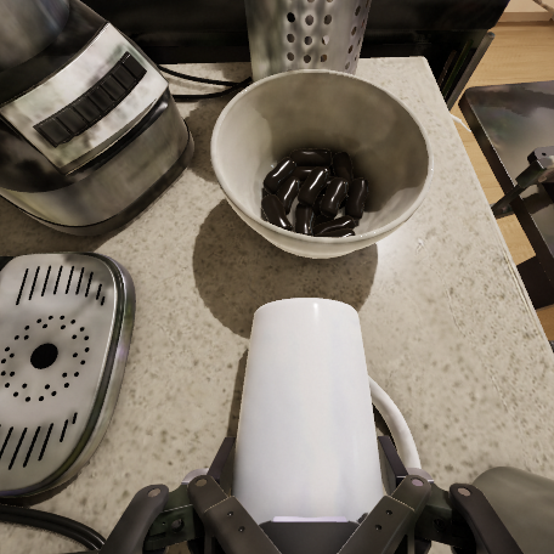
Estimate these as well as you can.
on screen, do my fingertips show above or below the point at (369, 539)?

Above

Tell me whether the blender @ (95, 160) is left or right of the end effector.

Left

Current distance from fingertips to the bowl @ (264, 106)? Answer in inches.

10.0 inches

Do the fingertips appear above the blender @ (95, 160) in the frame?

No

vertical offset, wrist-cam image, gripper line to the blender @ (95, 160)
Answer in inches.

Up: 7.6 inches

